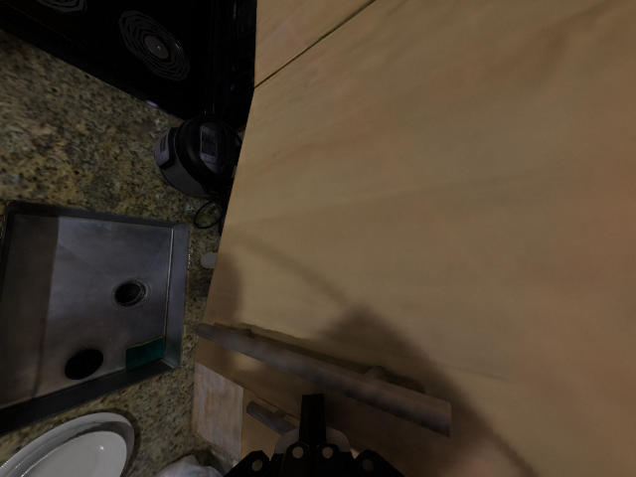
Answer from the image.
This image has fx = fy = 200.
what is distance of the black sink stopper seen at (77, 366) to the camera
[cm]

About 62.7 cm.

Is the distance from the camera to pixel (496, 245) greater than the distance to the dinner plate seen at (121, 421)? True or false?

False.

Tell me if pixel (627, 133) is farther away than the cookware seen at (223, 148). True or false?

False.

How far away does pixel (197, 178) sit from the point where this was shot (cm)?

About 63.5 cm.

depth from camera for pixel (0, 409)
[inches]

About 20.6 in.

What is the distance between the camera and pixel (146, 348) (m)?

About 0.763 m.

